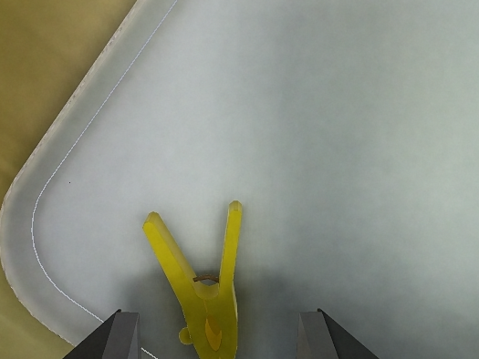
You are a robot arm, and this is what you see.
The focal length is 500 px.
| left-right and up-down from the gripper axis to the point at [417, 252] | Right 0.07 m, up 0.01 m. |
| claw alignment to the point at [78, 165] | Left 0.05 m, up 0.04 m. |
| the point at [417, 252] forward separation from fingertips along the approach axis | 0.03 m. |
